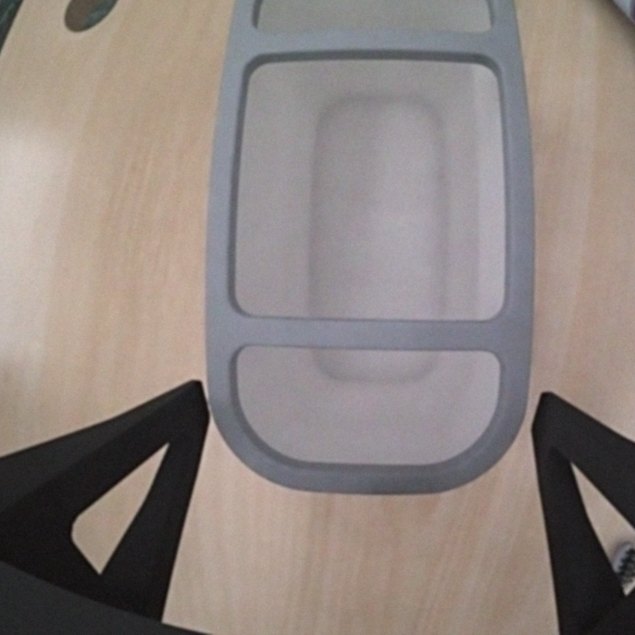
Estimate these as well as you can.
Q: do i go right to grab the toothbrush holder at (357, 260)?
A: Nope.
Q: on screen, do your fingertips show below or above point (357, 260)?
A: The fingertips appear below point (357, 260) in the image.
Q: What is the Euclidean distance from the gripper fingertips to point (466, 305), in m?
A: About 0.072 meters from point (466, 305).
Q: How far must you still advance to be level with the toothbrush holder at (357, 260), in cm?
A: Looks like 10.7 centimeters.
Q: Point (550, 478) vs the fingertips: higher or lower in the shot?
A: In the shot, point (550, 478) appears lower than the fingertips.
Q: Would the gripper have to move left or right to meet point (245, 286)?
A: I'm going with left.
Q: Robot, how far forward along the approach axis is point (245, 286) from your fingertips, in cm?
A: 2.7 centimeters from the fingertips.
